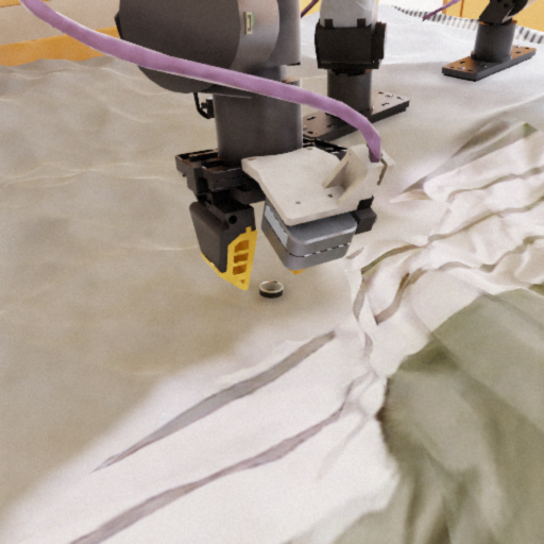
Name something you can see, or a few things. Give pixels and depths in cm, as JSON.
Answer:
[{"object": "black silver ring", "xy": [271, 286], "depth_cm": 42.5}]

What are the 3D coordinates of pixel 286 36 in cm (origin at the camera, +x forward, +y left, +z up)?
(27.2, -0.8, 13.3)

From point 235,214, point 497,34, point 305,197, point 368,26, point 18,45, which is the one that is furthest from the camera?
point 18,45

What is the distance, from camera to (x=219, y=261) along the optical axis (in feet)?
1.045

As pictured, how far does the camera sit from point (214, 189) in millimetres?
290

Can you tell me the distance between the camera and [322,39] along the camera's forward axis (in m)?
0.594

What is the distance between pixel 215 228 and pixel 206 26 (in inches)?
5.18

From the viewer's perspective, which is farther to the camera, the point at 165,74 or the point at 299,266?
the point at 299,266

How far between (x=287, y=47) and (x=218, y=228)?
114 millimetres

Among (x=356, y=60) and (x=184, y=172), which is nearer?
(x=184, y=172)

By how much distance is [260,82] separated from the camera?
187mm

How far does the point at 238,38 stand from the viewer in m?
0.200

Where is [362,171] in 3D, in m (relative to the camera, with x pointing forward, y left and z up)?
(0.247, -0.047, 0.052)

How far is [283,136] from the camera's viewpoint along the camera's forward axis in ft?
0.970

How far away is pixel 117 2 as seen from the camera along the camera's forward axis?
123.7 centimetres

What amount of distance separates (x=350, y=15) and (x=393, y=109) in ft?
0.586

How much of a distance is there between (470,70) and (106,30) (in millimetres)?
802

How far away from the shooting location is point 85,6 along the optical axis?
3.965 ft
